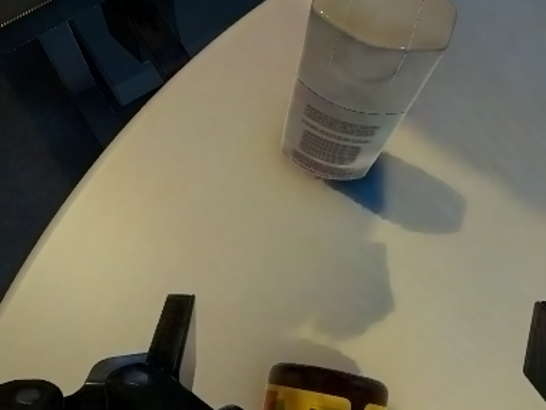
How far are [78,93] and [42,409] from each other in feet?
4.372

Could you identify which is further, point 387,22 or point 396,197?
point 396,197

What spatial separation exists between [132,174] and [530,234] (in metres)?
0.196

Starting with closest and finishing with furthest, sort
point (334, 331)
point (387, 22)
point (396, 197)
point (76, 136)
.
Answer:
point (387, 22), point (334, 331), point (396, 197), point (76, 136)

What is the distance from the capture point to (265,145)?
0.993ft

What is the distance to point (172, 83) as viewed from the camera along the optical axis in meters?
0.309

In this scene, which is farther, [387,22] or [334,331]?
[334,331]

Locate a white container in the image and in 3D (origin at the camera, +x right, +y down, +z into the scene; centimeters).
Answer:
(311, 136), at (1.7, -2.9, 26.4)

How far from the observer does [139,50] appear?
1.493ft

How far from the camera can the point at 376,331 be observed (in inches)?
11.00

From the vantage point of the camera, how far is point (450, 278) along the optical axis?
290mm

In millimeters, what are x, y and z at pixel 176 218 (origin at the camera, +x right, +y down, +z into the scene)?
(-47, 7, 288)

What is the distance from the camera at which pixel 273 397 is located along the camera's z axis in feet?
0.763

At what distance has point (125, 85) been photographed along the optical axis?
1.249 meters

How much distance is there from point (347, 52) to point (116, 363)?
126mm

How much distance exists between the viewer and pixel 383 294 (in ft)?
0.935

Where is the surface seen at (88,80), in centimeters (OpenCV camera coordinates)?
(-41.0, -27.4, 131.8)

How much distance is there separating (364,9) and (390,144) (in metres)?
0.123
